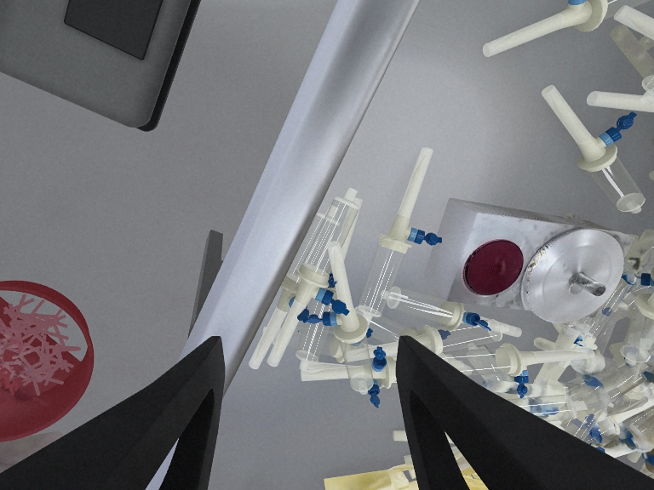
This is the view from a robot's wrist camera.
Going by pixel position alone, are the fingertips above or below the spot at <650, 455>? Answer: above
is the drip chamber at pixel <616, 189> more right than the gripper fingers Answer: yes
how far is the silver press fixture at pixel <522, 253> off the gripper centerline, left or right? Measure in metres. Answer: right by 0.110 metres
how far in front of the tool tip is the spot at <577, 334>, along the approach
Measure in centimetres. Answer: ~9.9 centimetres
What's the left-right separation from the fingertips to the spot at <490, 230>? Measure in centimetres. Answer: right by 9.1 centimetres
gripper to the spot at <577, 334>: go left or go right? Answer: right
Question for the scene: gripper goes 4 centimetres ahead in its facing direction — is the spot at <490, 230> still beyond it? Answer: yes
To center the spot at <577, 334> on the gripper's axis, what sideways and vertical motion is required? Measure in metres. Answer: right by 0.161 metres, down by 0.070 metres
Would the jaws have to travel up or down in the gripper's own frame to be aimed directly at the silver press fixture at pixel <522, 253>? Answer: down
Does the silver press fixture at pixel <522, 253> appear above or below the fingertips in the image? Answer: above
